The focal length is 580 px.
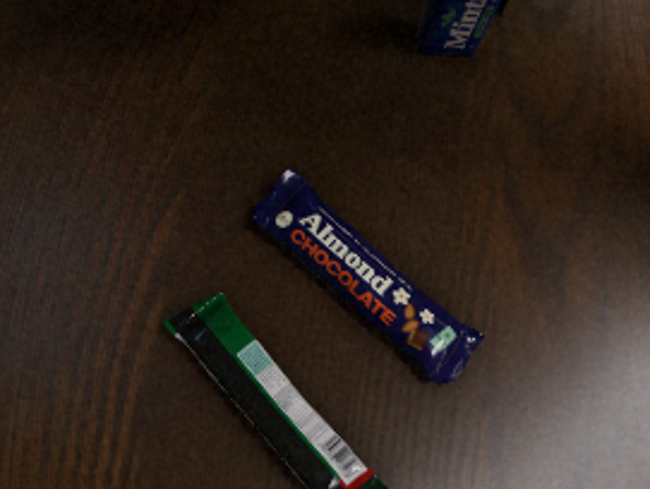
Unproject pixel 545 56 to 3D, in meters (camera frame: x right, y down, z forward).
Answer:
(0.153, -0.141, 0.386)

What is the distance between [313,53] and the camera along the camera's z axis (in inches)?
14.48

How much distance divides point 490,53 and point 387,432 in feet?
0.865

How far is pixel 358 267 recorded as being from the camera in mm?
299

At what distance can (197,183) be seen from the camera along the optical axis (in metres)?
0.329

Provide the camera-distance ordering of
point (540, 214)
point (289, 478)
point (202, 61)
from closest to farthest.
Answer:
point (289, 478), point (540, 214), point (202, 61)

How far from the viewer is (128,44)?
0.363 meters

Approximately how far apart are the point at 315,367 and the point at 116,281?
11.9 cm

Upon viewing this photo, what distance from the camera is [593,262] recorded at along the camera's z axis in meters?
0.329

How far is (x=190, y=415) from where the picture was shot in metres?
0.282

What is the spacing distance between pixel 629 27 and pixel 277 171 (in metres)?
0.315

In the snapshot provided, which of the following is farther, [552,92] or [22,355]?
[552,92]

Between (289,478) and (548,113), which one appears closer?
(289,478)

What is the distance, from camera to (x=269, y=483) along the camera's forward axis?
0.893 ft

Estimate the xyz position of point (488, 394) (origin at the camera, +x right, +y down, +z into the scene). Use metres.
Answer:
(0.087, 0.080, 0.295)

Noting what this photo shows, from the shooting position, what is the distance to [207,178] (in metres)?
0.330

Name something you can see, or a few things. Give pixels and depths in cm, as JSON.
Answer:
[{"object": "dark blue chocolate bar", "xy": [372, 276], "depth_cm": 29.8}]

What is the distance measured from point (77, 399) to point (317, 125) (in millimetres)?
206
